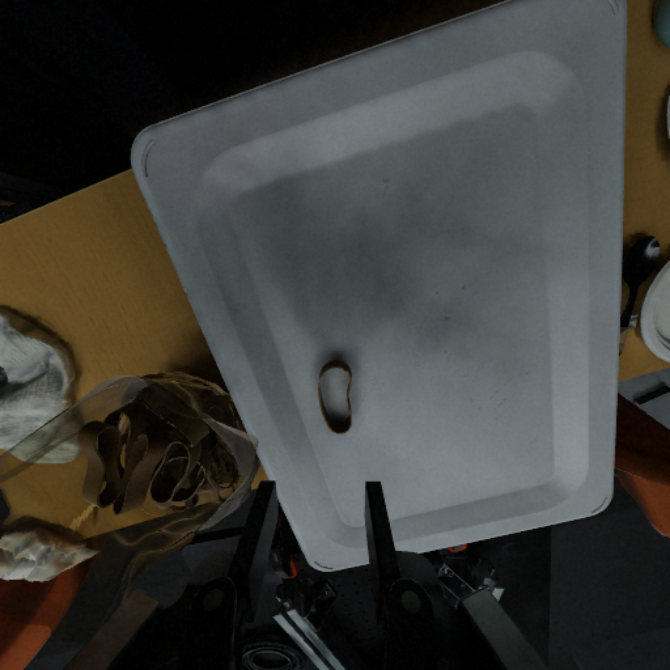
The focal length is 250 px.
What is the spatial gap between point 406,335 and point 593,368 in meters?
0.13

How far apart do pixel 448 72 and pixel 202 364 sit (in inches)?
14.38

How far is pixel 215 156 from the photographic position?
0.451ft

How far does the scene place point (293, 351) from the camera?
17.7 centimetres

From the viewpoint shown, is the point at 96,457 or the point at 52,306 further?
the point at 52,306

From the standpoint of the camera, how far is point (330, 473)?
20.8cm

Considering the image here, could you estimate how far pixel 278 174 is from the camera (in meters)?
0.15

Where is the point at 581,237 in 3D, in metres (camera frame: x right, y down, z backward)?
(0.148, -0.058, -0.152)

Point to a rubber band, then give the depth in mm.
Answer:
[134,486], 168 mm

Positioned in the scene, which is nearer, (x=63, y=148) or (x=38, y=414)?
(x=38, y=414)

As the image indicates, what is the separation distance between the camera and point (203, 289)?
158 millimetres

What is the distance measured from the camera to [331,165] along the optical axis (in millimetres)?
146

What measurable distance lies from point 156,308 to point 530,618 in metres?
0.82

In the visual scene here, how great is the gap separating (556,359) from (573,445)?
7.7cm

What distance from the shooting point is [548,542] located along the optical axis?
0.41 m

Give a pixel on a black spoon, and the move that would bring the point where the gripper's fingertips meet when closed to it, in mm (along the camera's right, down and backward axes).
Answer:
(643, 264), offset (383, -160, -191)

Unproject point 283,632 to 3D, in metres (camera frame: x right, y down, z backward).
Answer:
(-0.097, 0.557, -0.474)

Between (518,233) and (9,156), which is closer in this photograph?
(518,233)

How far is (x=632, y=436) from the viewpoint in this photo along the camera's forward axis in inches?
19.14
